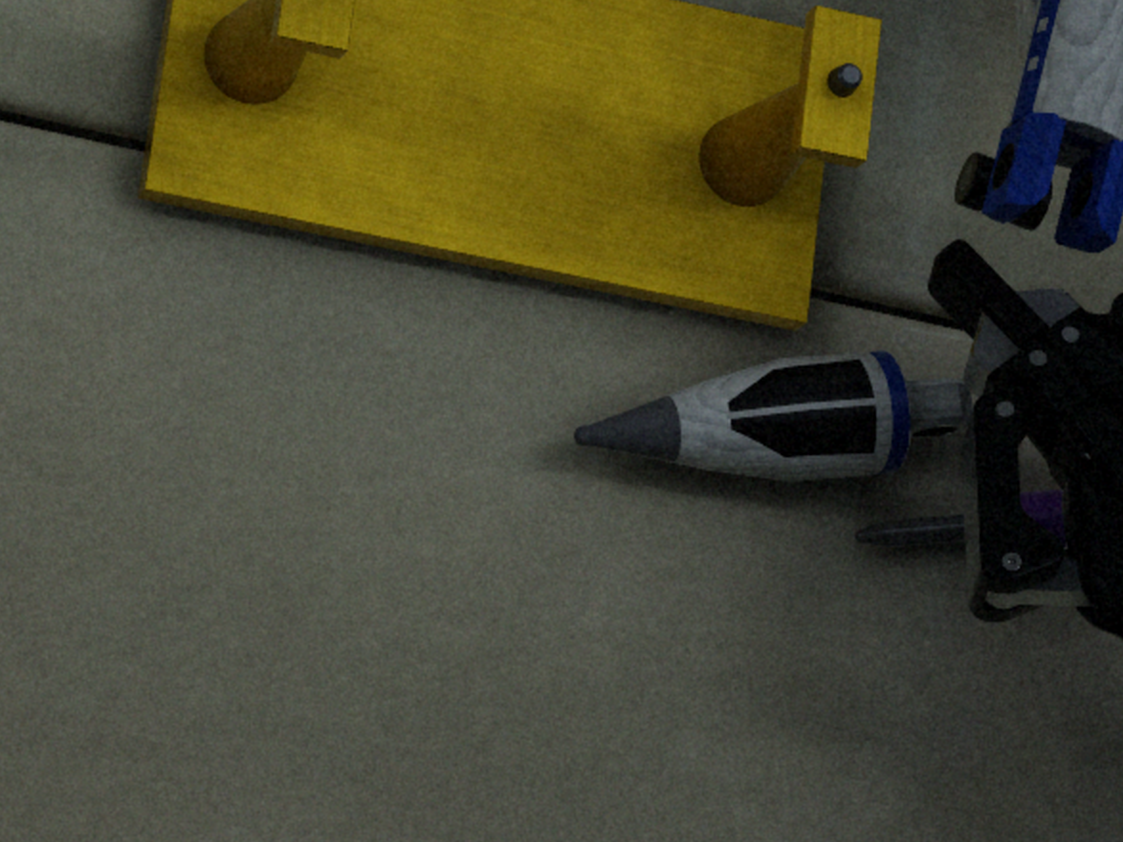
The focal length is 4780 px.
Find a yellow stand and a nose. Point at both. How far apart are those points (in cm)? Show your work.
Yellow stand: at (418, 44), depth ≈ 138.4 cm
Nose: at (756, 406), depth ≈ 137.0 cm
Gap across the image ≈ 14.3 cm
Depth gap = 138.4 - 137.0 = 1.4 cm
Distance = sqrt(gap across the image^2 + depth gap^2) = sqrt(14.3^2 + 1.4^2) = 14.4 cm
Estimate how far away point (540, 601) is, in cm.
137.3
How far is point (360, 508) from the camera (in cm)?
136.2
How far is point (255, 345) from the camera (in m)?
1.36
